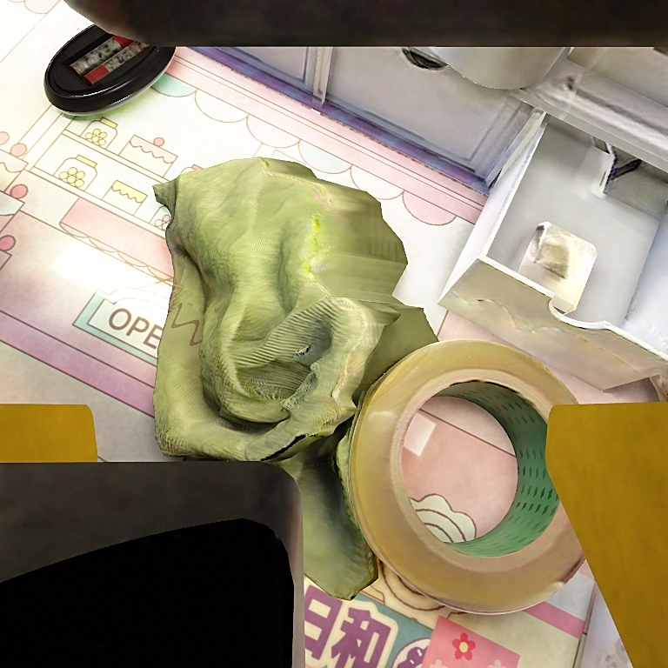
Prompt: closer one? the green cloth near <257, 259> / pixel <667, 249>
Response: green cloth near <257, 259>

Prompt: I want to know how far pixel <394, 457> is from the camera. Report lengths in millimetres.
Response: 205

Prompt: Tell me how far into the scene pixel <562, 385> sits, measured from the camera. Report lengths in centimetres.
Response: 22.6

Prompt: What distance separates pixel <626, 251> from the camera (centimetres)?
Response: 29.2

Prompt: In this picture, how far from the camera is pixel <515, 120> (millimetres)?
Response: 253

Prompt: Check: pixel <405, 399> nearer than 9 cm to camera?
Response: no

